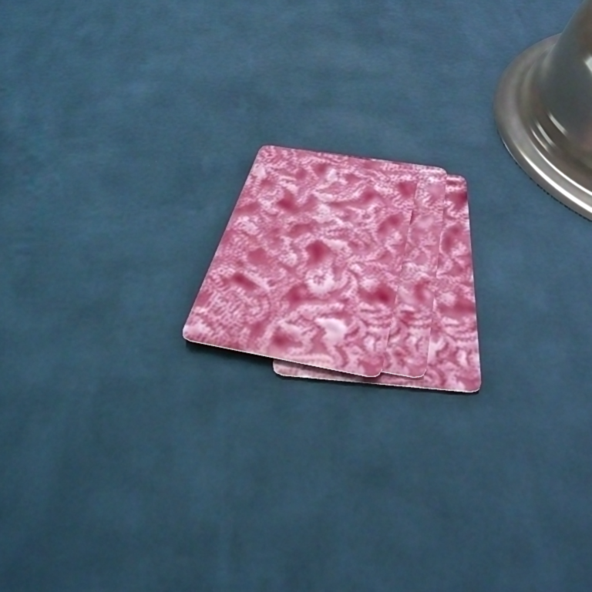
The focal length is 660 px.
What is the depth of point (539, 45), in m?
0.278
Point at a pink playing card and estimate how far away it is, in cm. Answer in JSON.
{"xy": [339, 243], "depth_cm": 20.7}
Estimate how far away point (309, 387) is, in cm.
18.1
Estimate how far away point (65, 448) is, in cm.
17.0
